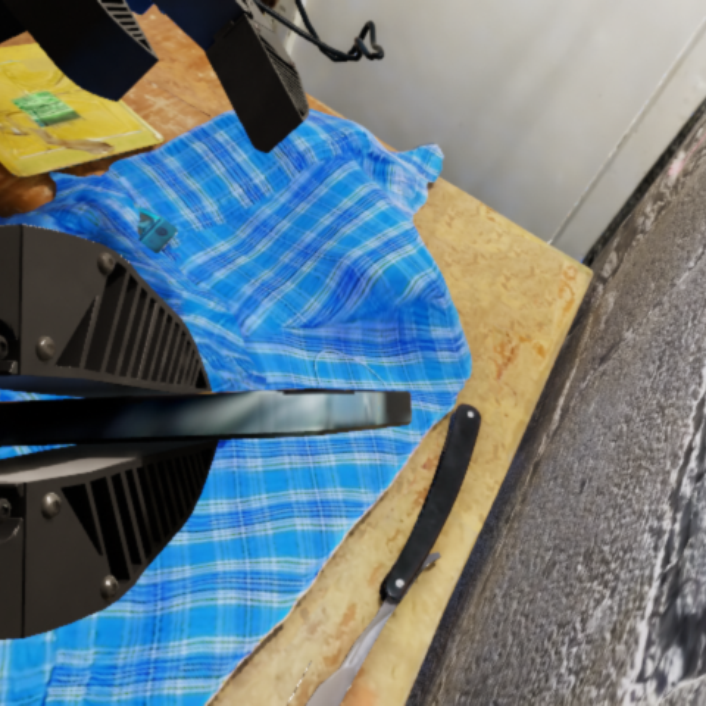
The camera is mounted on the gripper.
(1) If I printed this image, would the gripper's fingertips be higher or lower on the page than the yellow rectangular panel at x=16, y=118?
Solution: lower
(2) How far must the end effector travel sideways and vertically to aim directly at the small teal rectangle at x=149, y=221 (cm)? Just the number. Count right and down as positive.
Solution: [-16.7, -10.9]
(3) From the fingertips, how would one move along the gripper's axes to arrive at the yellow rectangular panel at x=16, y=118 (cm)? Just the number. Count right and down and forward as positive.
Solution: [-26.3, -18.0, +29.3]
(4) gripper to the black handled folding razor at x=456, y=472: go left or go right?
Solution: right
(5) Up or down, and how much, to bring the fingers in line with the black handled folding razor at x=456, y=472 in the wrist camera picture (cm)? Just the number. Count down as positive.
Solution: +3.9
